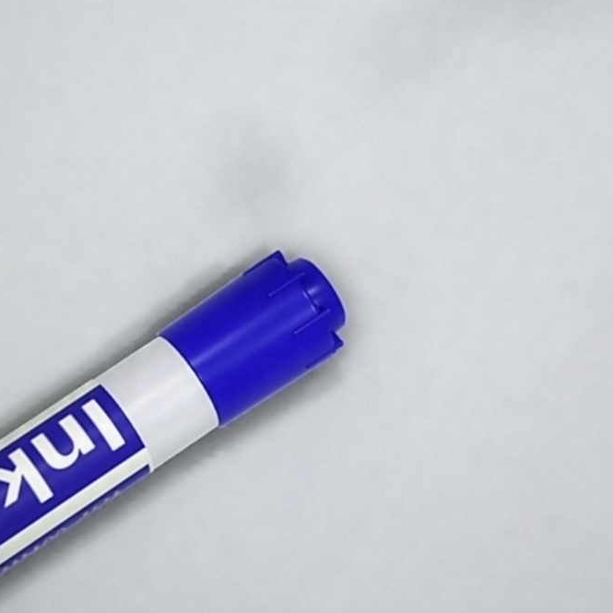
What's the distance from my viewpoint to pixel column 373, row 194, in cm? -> 52.0 cm.
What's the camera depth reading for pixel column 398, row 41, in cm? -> 52.7 cm.
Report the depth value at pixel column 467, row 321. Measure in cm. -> 51.7 cm.
